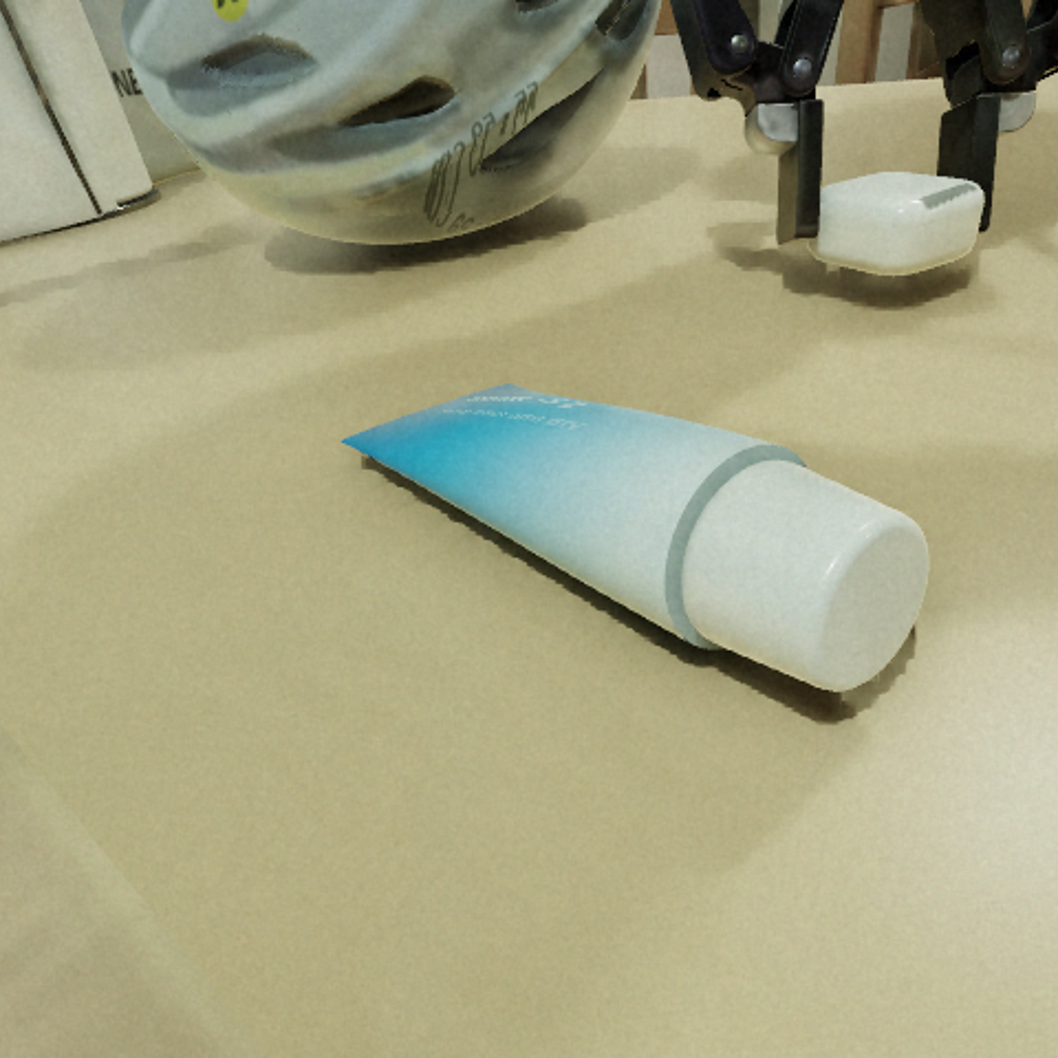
the white case width (real) (millimetres) = 44
